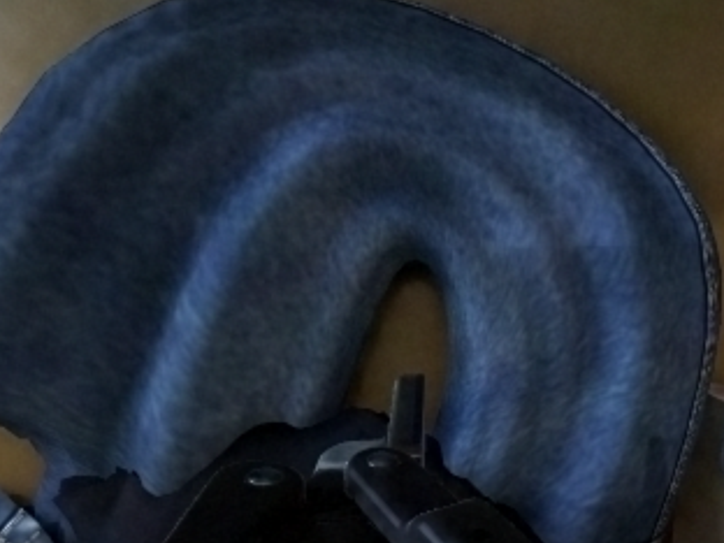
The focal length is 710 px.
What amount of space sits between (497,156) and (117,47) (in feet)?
0.39

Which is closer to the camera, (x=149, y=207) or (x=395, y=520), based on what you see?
(x=395, y=520)

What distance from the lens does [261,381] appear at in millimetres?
230

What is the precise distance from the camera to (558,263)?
8.68 inches

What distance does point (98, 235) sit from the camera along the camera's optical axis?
0.23 m

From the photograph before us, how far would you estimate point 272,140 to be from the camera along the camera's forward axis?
0.775ft

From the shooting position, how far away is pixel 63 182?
0.23 meters

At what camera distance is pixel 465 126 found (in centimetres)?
23.5

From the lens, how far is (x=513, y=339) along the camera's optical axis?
0.22 metres

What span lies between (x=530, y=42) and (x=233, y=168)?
117 mm

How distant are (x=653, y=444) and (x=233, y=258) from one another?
0.14 m

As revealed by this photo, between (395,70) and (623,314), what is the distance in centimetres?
10.6

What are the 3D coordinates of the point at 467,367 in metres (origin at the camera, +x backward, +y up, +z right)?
(-0.232, -0.032, 0.036)

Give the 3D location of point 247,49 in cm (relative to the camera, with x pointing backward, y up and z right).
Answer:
(-23.5, 6.7, -3.4)

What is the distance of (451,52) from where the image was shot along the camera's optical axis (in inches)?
9.45

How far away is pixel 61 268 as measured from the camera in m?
0.23

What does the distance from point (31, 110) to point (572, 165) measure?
6.39 inches

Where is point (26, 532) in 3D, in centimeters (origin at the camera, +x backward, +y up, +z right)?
(-27.4, -9.9, -12.4)

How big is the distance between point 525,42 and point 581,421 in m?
0.14
